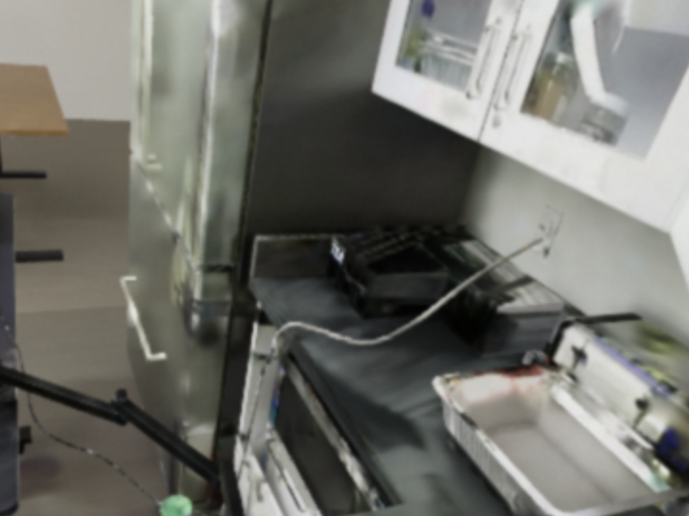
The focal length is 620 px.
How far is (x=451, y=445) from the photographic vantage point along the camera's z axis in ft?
3.528

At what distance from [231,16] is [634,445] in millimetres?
1048

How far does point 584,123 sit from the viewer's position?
0.937 metres

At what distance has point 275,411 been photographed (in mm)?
1662

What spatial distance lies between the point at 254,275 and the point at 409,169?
0.462 meters

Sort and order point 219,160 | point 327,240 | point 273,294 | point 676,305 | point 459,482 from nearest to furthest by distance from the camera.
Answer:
1. point 459,482
2. point 676,305
3. point 219,160
4. point 273,294
5. point 327,240

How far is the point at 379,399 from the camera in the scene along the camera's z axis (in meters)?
1.159

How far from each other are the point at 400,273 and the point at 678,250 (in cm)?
69.2

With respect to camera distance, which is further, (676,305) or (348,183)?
(348,183)

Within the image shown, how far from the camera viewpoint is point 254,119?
1362 mm

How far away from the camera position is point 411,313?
1478 mm

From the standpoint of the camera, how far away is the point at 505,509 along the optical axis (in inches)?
37.93

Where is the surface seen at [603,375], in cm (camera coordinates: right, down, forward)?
(44.2, 20.7, 112.7)

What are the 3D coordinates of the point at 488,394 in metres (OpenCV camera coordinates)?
(0.253, 0.246, 1.130)

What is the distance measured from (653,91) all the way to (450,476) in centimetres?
61.6

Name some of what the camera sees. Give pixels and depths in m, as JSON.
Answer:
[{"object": "metal tray", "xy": [551, 467], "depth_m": 1.084}]

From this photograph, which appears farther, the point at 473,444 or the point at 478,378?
the point at 478,378

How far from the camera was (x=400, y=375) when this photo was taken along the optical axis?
4.097 feet
